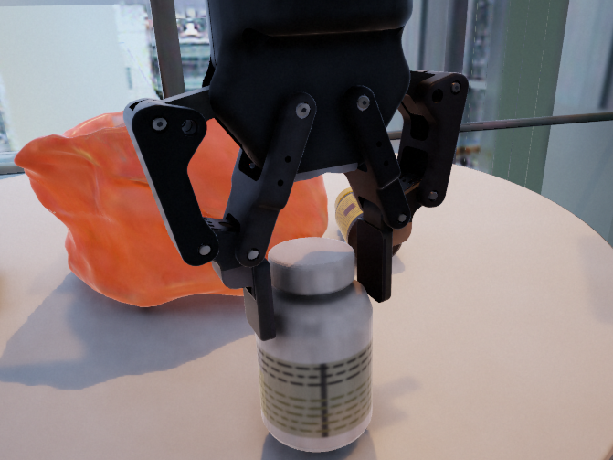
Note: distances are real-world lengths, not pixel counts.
what is distance between the point at (341, 444) and the point at (287, 21)
Answer in a sentence.
Answer: I'd say 18 centimeters.
How far off is the point at (61, 390) from whoever took this picture? Answer in a sentence.
Answer: Its depth is about 29 centimeters.
How far does the camera sit from the point at (341, 444)? Answer in a sentence.
Answer: Its depth is about 22 centimeters.
